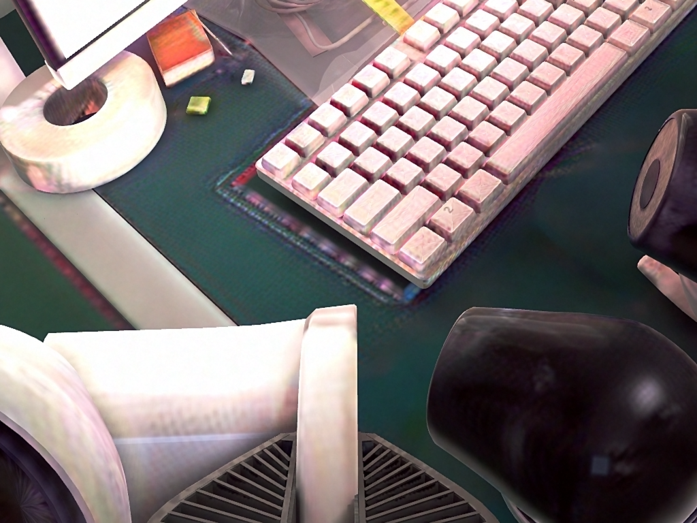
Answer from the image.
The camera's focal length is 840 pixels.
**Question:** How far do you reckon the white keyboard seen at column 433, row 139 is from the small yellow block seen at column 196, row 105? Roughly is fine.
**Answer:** 16 cm

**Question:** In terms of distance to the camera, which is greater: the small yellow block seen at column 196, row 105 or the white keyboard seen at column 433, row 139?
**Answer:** The small yellow block

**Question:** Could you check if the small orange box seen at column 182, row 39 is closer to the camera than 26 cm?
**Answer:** No

